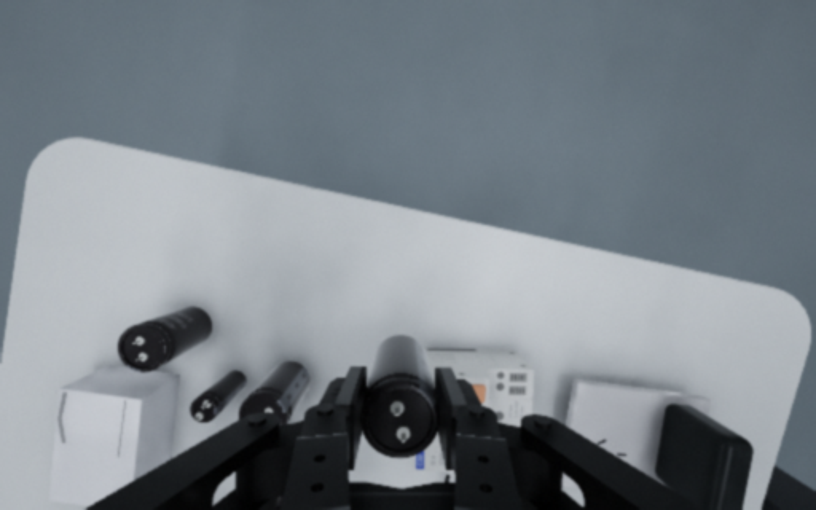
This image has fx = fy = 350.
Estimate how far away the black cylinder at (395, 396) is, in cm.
13.3
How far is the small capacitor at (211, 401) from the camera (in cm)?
23.3
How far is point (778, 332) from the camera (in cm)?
26.8
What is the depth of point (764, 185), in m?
0.98
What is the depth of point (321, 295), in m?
0.26
